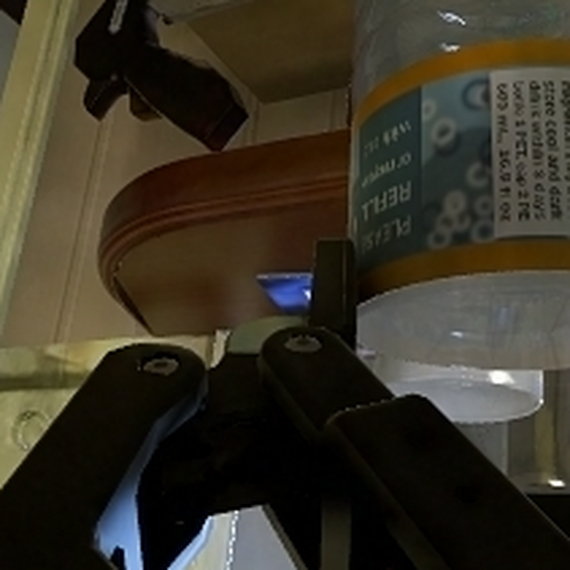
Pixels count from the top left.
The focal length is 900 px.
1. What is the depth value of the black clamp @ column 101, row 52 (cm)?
Measured from the camera, the black clamp @ column 101, row 52 is 57.8 cm away.
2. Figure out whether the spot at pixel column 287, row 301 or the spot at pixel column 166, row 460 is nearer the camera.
Between the spot at pixel column 166, row 460 and the spot at pixel column 287, row 301, the lens is nearest to the spot at pixel column 166, row 460.
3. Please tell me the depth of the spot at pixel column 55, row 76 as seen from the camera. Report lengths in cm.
The spot at pixel column 55, row 76 has a depth from the camera of 90.8 cm.
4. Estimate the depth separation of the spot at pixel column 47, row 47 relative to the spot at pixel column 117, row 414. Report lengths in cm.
Along the depth axis, the spot at pixel column 47, row 47 lies beyond the spot at pixel column 117, row 414 by 81.6 cm.
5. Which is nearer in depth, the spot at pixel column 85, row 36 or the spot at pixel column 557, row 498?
Of the spot at pixel column 85, row 36 and the spot at pixel column 557, row 498, the shallower in depth is the spot at pixel column 557, row 498.
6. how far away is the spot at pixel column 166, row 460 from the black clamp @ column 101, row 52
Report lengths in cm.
The black clamp @ column 101, row 52 and the spot at pixel column 166, row 460 are 50.7 cm apart.
